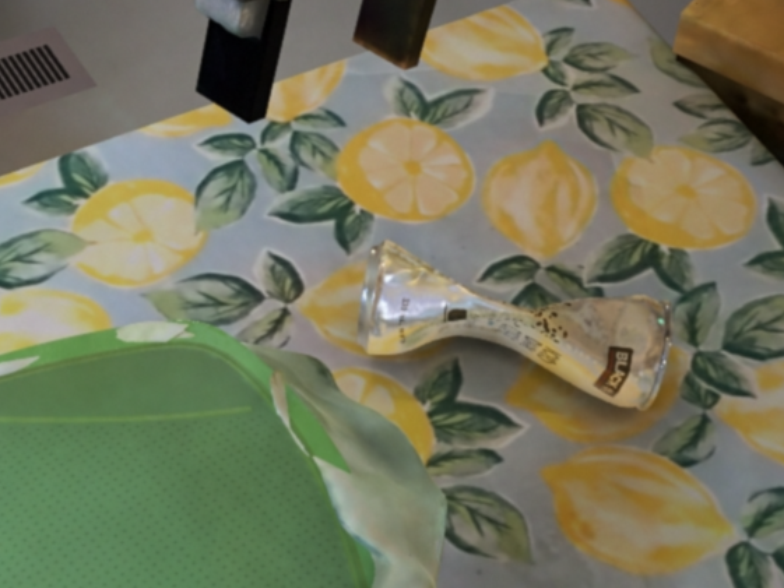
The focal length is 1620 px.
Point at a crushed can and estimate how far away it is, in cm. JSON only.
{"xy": [603, 365], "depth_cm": 75.1}
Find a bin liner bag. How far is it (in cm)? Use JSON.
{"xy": [400, 544], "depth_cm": 49.6}
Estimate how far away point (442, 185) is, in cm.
89.4
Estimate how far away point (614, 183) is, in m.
0.89
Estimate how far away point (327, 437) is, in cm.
52.6
